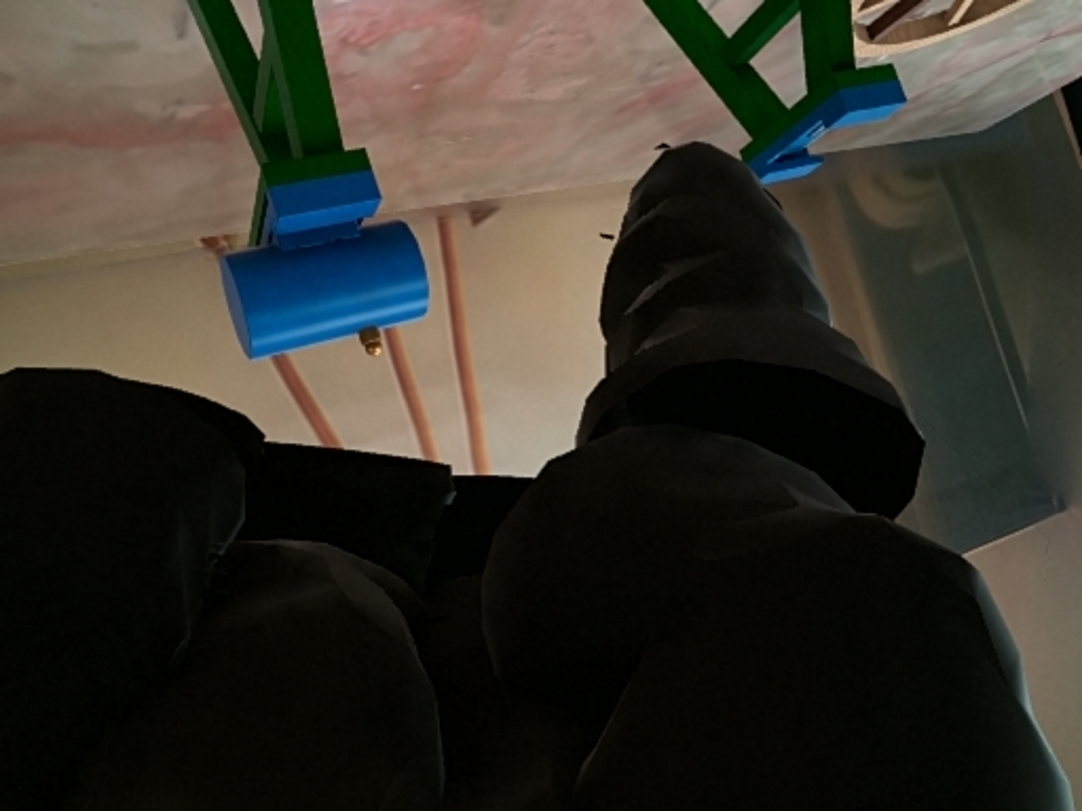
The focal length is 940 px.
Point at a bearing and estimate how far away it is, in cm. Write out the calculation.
Pixel: (263, 298)
Endpoints: (222, 284), (426, 277)
Span in the image = sqrt((426 - 222)^2 + (284 - 277)^2) = 204 px
Actual span: about 4.9 cm
Depth = focal length * actual span / span in the image = 940 * 4.9 / 204 = 22.6 cm
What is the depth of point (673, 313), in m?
0.072
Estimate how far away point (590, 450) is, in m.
0.061
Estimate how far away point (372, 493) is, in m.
0.072
